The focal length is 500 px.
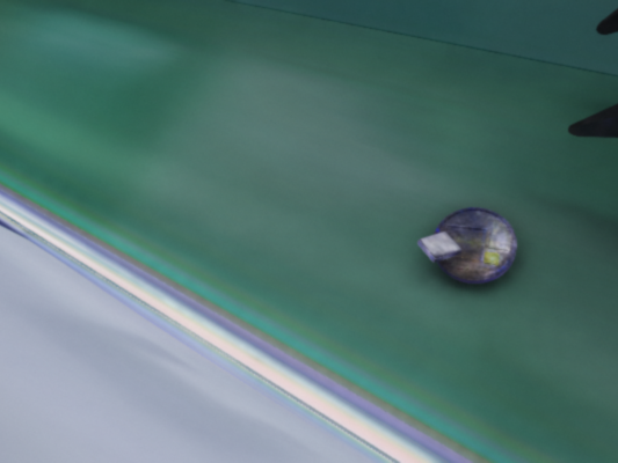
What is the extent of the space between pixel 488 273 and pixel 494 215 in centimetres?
3.3

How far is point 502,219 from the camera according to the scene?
0.27 m

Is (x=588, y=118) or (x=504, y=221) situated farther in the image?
(x=504, y=221)

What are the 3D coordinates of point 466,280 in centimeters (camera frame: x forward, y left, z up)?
(26.5, -8.6, -2.6)

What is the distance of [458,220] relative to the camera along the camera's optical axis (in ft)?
0.91

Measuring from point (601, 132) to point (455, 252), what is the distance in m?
0.09

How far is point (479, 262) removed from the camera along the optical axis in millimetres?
266

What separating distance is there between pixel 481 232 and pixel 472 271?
2.4 cm

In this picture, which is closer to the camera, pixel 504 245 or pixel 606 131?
pixel 606 131

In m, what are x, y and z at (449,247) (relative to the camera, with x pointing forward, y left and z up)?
(0.262, -0.076, -0.008)

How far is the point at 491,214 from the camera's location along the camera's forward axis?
274mm

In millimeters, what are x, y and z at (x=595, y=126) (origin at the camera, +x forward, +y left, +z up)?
(229, -131, 47)

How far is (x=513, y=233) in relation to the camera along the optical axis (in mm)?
266

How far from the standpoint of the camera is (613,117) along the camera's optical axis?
0.22 meters

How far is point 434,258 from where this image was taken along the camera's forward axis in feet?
0.84

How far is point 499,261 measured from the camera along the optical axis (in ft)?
0.86

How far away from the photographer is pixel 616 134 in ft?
0.74
